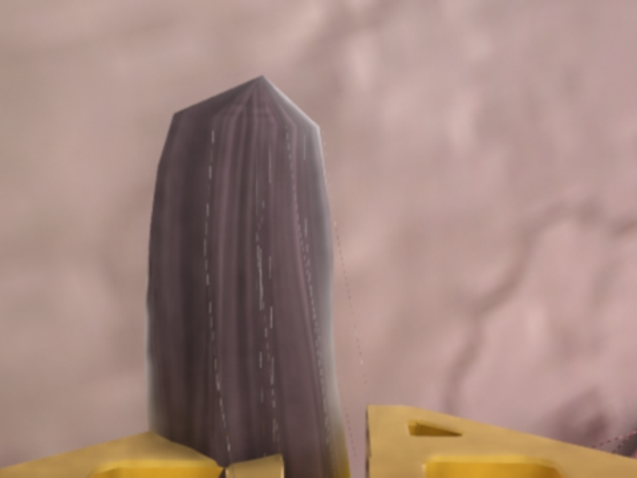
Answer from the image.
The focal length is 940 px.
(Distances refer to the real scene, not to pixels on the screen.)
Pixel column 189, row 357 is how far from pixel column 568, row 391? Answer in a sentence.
From pixel column 568, row 391 to pixel column 189, row 357 it is 11.5 centimeters.
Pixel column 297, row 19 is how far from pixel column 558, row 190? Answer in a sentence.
From pixel column 558, row 190 to pixel column 297, row 19 it is 5.8 centimeters.
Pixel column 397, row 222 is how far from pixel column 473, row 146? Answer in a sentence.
From pixel column 473, row 146 to pixel column 397, row 222 it is 1.8 centimeters.
